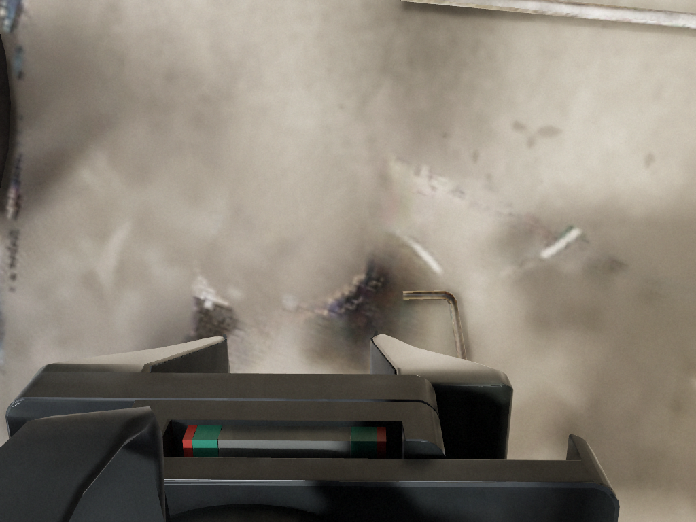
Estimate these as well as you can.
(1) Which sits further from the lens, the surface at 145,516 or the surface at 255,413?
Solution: the surface at 255,413
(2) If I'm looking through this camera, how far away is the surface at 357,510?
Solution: 10.7 cm
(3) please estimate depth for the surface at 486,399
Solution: 13.3 cm
